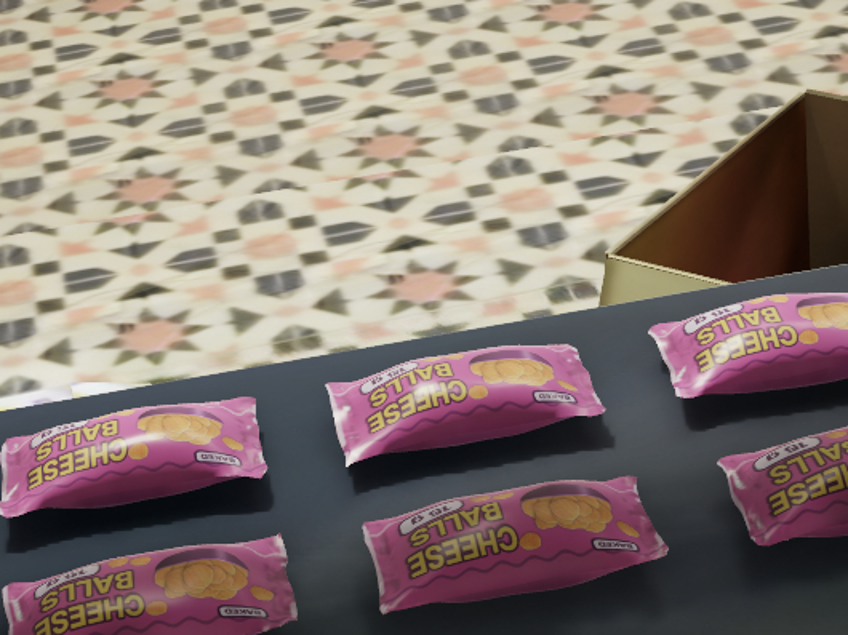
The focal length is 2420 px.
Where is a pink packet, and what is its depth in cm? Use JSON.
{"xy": [184, 450], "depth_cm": 119.5}
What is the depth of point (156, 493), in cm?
119.5
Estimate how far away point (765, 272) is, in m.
2.003
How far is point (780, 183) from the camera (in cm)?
199.0
